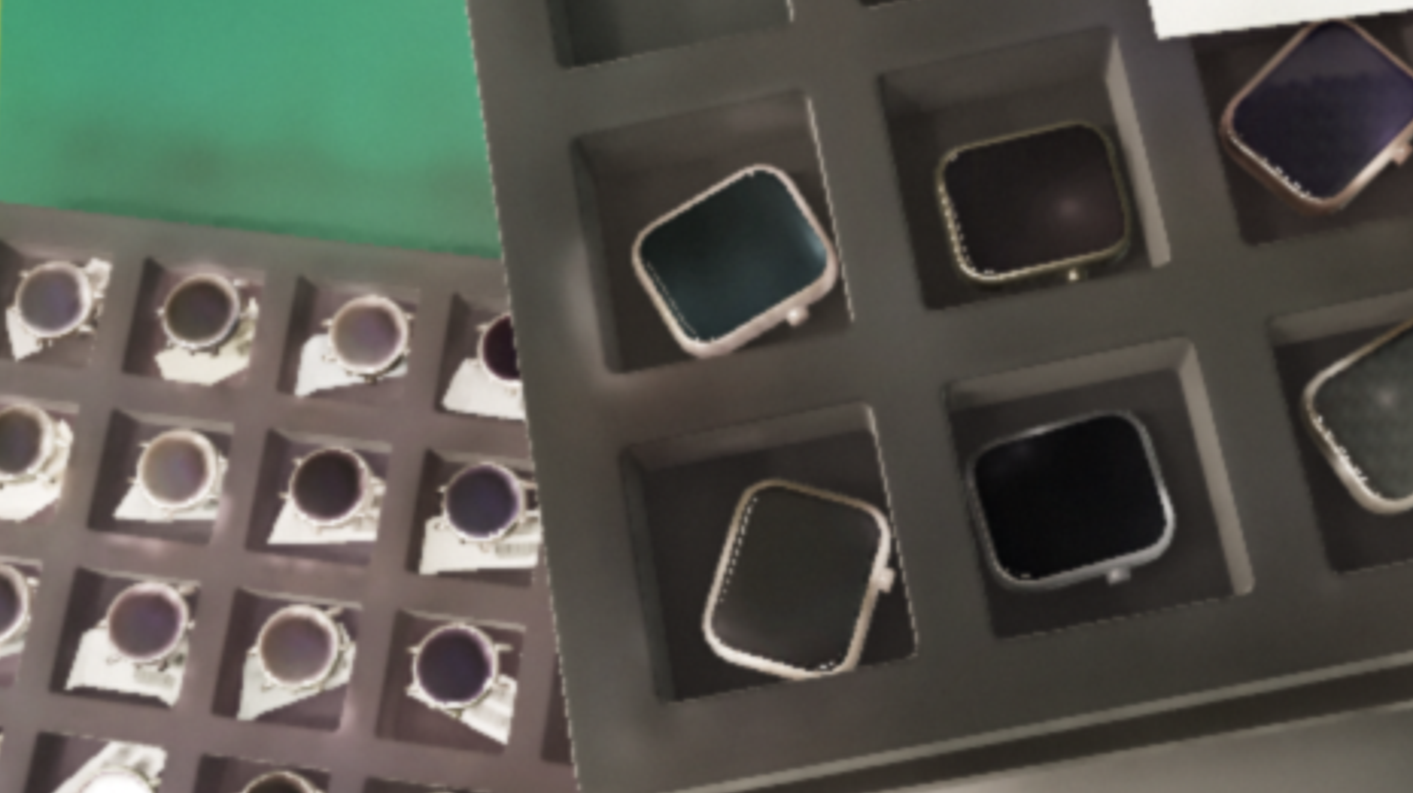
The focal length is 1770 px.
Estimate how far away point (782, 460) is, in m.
0.427
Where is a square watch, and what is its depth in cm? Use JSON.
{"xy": [782, 530], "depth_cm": 41.1}
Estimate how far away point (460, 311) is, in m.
0.844
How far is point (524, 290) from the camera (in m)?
0.412
